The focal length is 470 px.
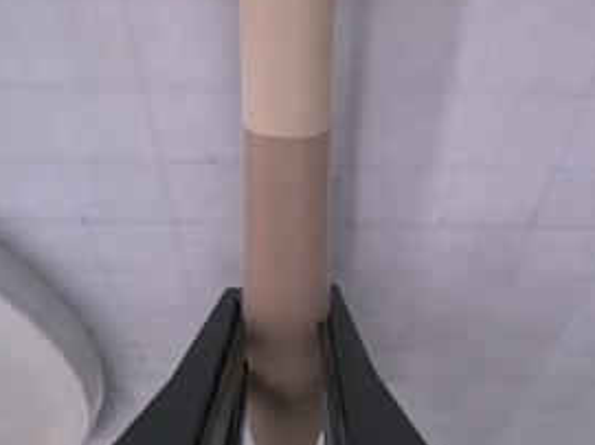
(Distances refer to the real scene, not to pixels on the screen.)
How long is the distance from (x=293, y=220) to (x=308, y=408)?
0.214 feet

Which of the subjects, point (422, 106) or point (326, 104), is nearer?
point (326, 104)

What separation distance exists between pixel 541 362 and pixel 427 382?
41 millimetres

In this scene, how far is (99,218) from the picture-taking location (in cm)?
12.6

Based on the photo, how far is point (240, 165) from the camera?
113mm

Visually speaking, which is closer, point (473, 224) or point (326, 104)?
point (326, 104)

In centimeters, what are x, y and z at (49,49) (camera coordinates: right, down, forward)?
(-5.0, -3.6, 9.4)

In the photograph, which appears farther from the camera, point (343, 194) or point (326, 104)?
point (343, 194)

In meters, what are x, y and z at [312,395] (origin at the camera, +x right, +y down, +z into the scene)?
(0.004, 0.043, 0.121)

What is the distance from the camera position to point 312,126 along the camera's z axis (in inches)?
2.75

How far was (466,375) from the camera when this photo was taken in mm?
176

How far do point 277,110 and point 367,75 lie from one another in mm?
36

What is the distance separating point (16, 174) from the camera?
0.12 m

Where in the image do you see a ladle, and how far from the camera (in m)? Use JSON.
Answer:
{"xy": [282, 426], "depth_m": 0.131}

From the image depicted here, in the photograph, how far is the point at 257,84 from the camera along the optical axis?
66mm

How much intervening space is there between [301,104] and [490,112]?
0.05 meters

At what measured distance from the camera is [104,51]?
0.09 metres

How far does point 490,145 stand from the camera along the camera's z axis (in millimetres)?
107
